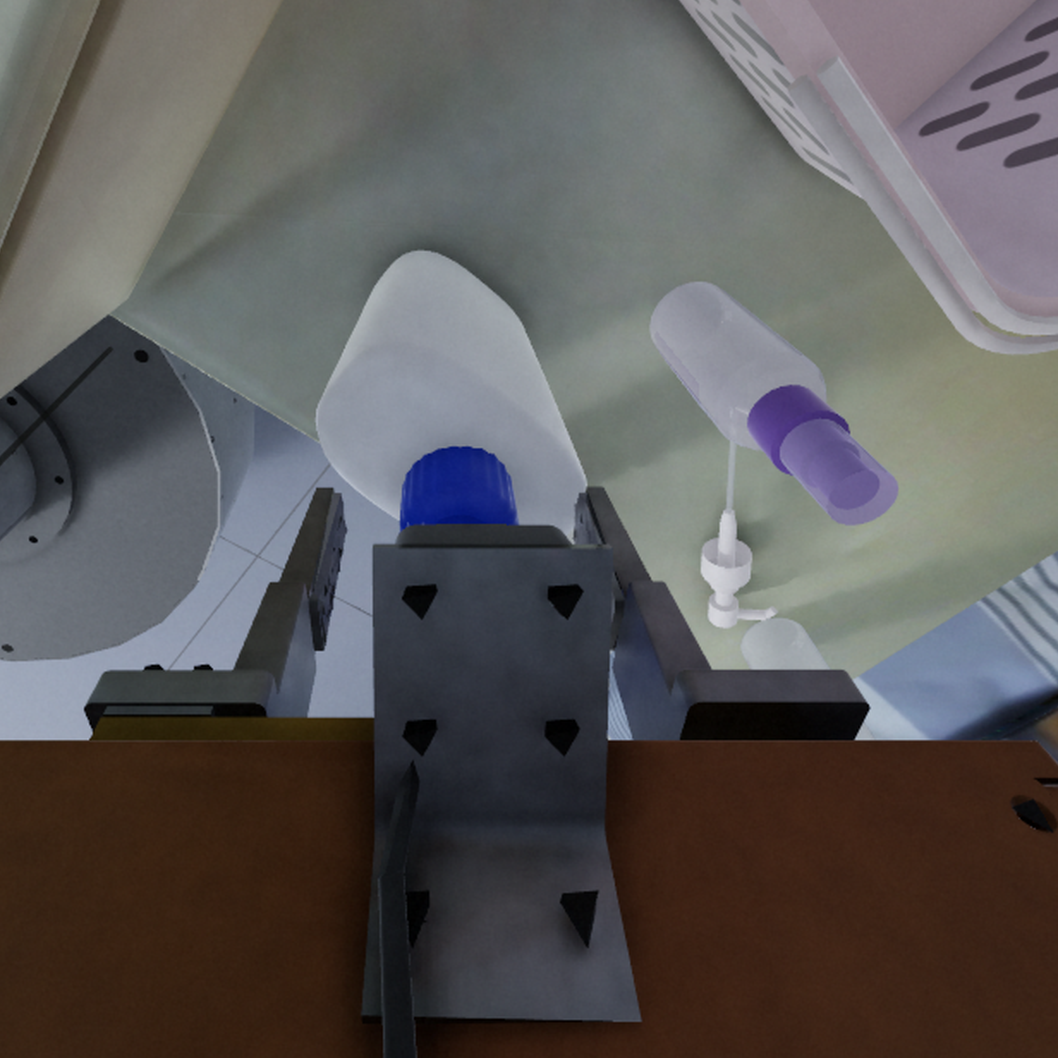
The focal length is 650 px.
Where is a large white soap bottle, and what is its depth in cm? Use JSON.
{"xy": [392, 375], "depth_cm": 17.6}
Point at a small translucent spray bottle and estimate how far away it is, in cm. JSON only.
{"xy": [720, 382], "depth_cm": 22.9}
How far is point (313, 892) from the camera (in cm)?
7.3
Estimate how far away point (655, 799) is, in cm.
8.3
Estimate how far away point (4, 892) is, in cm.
7.3
